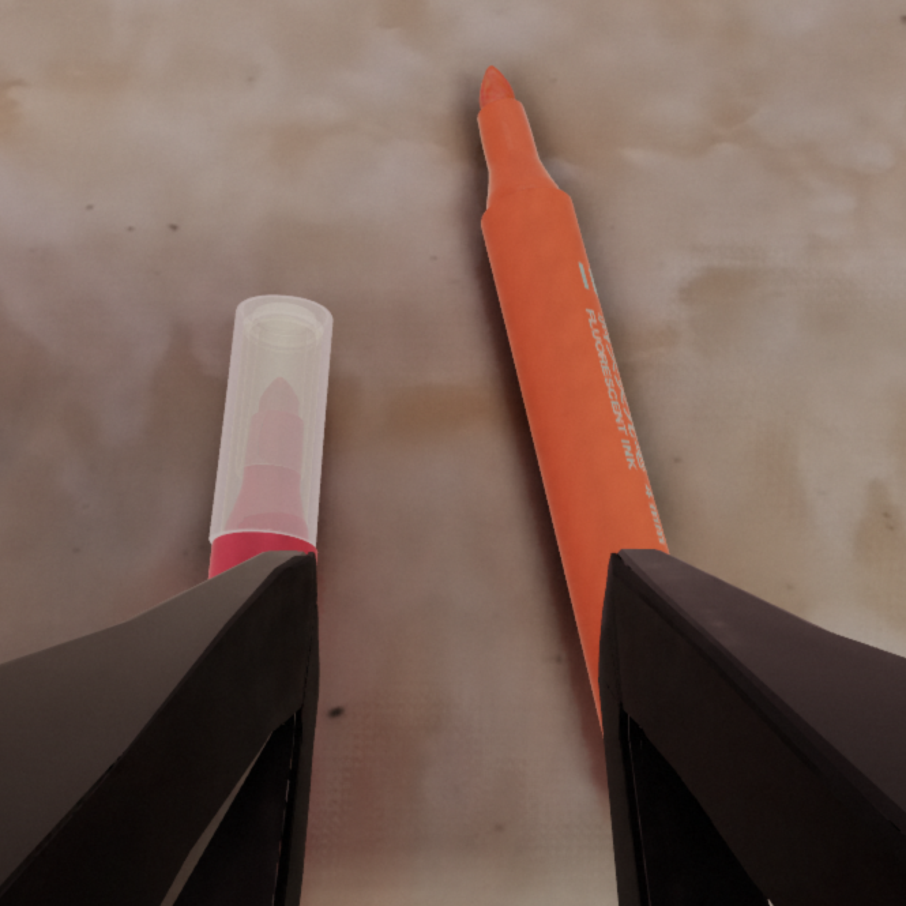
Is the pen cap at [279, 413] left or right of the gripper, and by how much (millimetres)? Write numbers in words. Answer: Left: twenty-five millimetres
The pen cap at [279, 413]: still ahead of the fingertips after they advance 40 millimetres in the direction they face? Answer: Yes
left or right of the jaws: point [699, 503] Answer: Right
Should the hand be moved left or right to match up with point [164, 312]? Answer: Left
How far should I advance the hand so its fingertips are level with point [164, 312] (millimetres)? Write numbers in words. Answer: Ninety-eight millimetres
